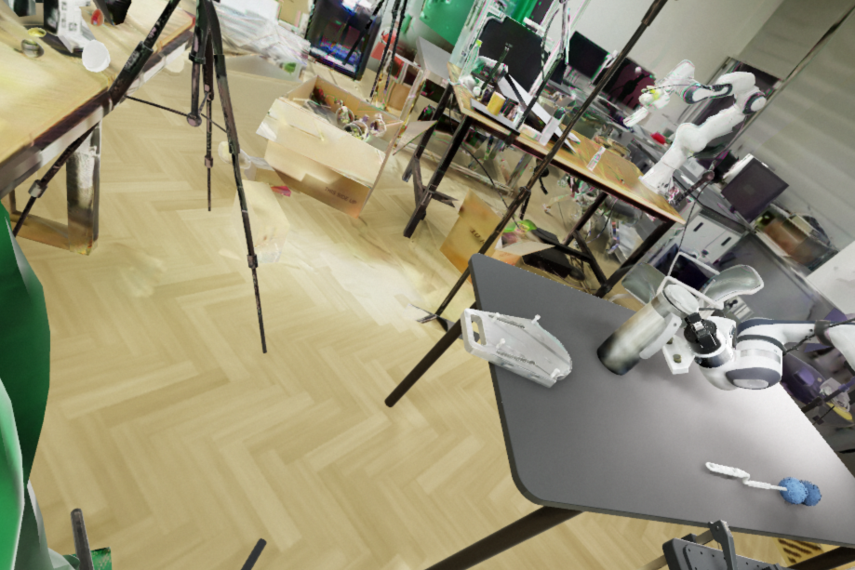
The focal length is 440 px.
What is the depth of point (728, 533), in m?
0.816
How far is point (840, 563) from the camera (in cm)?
121.9
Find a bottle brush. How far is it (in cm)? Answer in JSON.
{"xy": [811, 492], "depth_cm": 106.0}
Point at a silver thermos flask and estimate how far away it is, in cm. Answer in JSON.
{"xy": [645, 334], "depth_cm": 104.7}
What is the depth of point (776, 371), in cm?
104.2
